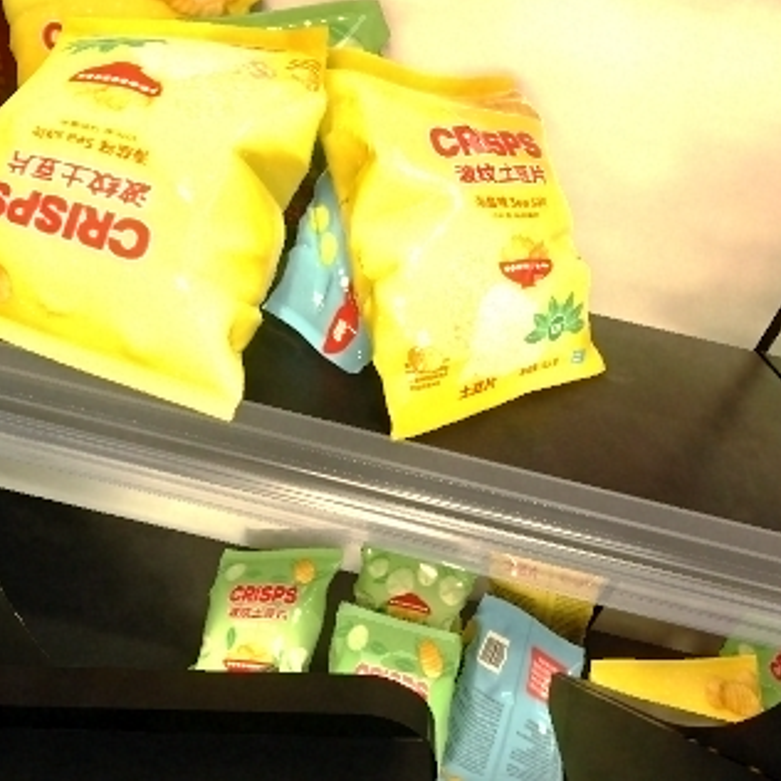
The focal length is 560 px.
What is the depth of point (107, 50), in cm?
27.9
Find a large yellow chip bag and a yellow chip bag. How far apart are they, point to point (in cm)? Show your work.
Large yellow chip bag: pixel (475, 302), depth ≈ 31.7 cm
Yellow chip bag: pixel (213, 124), depth ≈ 26.8 cm
Offset in the image plane ≈ 15.5 cm
Depth offset = 31.7 - 26.8 = 4.9 cm
Straight-line distance = sqrt(offset in the image plane^2 + depth offset^2) = sqrt(15.5^2 + 4.9^2) = 16.3 cm
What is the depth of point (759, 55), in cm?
40.2
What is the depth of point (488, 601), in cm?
56.5
